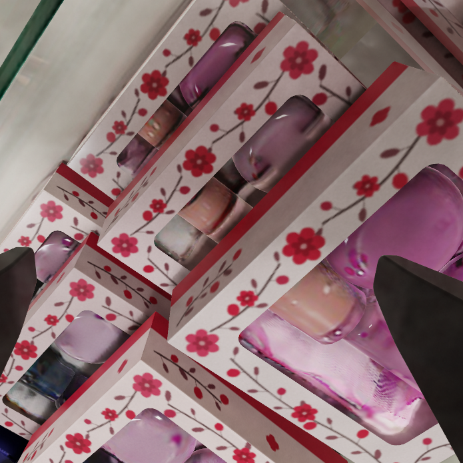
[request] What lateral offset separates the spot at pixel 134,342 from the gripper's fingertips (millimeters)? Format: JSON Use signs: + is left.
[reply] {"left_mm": 34}
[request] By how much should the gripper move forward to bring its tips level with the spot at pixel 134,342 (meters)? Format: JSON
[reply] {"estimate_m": 0.126}
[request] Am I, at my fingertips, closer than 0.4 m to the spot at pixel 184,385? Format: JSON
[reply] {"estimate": true}
